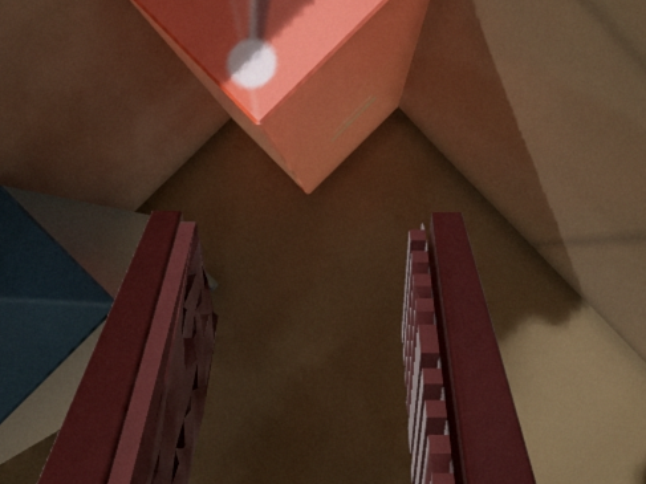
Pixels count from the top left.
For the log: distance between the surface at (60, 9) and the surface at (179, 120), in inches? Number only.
4.7
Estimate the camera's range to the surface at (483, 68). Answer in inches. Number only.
7.9
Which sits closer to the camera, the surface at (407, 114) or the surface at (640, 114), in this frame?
surface at (640, 114)
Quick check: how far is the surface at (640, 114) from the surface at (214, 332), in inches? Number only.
4.0
